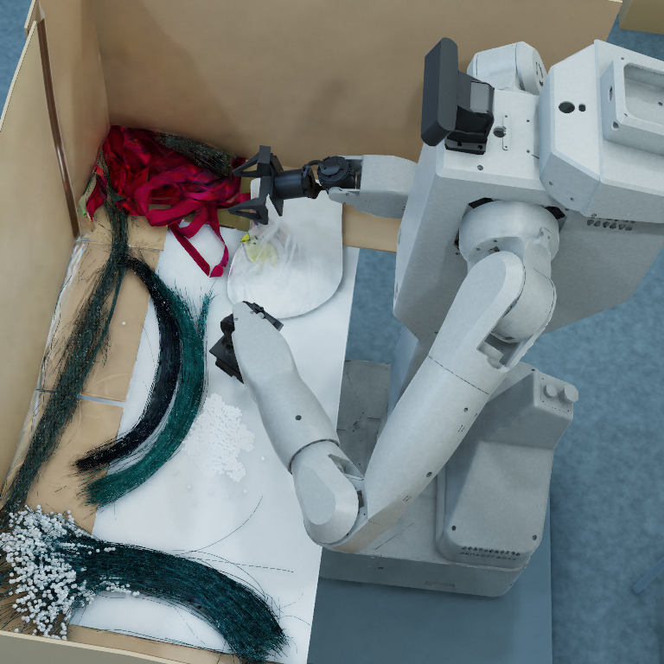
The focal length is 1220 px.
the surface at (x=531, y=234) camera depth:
1.84 m
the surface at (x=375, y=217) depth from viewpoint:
2.60 m
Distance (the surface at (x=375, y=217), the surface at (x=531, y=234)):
0.79 m
